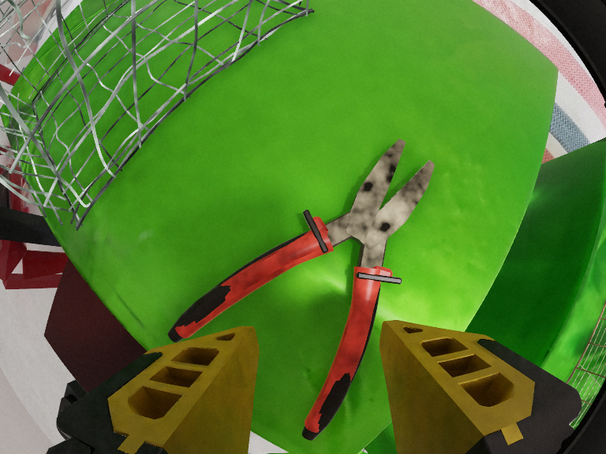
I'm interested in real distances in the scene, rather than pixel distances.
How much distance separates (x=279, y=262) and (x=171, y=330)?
0.07m

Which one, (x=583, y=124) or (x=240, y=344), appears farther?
(x=583, y=124)

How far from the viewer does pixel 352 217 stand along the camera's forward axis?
0.426ft

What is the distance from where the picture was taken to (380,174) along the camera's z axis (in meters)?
0.13

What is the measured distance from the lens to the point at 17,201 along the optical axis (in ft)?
1.18

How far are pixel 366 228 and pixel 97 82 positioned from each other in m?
0.26

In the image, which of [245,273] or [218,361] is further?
[245,273]

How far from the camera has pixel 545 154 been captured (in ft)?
1.20

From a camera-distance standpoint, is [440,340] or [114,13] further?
[114,13]

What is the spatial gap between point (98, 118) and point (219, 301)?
0.11m

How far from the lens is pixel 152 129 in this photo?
5.97 inches

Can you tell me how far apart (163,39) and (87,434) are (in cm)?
25.7

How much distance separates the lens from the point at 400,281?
0.402 feet

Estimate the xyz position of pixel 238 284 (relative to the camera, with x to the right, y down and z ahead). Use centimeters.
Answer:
(-3.2, 2.8, 12.7)

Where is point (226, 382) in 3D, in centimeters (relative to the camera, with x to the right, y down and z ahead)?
(-2.0, 4.0, 5.8)

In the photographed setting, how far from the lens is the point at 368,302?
0.12 meters

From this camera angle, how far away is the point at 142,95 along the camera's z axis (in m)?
0.16
